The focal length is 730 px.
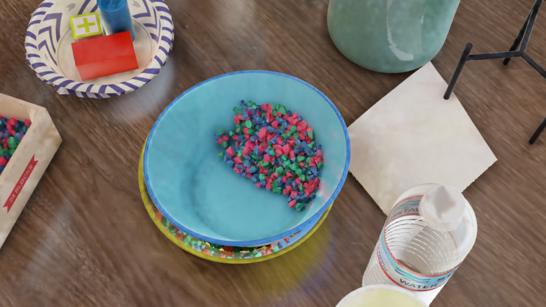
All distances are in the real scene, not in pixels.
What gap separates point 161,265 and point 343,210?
17.9 centimetres

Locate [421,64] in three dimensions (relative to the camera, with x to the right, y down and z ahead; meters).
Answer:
(0.156, -0.093, 0.768)

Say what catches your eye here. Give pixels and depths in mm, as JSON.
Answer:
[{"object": "black stand", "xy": [521, 53], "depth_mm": 674}, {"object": "wooden box", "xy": [2, 212], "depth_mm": 657}, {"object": "gravel", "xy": [299, 158], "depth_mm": 658}, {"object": "red block", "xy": [107, 55], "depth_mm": 736}]

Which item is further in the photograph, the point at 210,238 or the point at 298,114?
the point at 298,114

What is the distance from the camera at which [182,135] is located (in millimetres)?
667

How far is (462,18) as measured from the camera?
810 millimetres

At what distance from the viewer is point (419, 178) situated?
27.52 inches

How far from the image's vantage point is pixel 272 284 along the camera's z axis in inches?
26.19

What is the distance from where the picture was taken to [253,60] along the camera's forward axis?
778mm

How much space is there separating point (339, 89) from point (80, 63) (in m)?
0.264

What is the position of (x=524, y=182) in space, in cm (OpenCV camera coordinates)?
(24.8, 2.8, 71.8)

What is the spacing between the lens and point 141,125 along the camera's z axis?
73.9 cm

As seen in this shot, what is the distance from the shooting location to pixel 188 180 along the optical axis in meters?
0.671

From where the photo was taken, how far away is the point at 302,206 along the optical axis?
651 mm

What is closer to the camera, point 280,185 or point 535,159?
point 280,185

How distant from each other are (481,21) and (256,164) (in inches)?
12.55

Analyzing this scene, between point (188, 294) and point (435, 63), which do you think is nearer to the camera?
point (188, 294)

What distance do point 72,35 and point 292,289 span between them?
1.182ft
